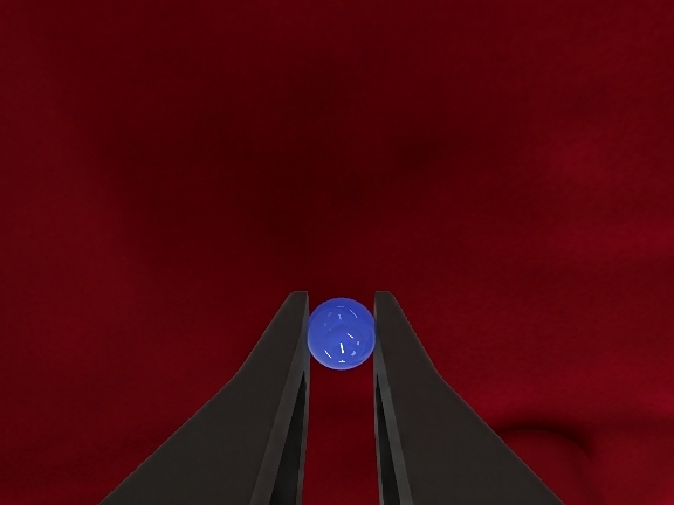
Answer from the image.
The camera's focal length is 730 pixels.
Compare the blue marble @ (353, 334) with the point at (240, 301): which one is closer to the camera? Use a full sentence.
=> In the comparison between the blue marble @ (353, 334) and the point at (240, 301), the closer to the camera is the blue marble @ (353, 334).
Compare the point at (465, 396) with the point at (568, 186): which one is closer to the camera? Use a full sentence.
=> In the comparison between the point at (465, 396) and the point at (568, 186), the closer to the camera is the point at (568, 186).
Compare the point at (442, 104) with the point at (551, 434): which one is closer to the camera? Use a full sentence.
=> In the comparison between the point at (442, 104) and the point at (551, 434), the closer to the camera is the point at (442, 104).
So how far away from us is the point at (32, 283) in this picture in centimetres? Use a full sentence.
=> The point at (32, 283) appears at a camera distance of 21.1 cm.
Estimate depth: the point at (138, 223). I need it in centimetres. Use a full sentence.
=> From the viewpoint of this photo, the point at (138, 223) is 19.4 cm away.
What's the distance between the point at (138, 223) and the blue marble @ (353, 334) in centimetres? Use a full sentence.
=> The point at (138, 223) and the blue marble @ (353, 334) are 8.7 cm apart.
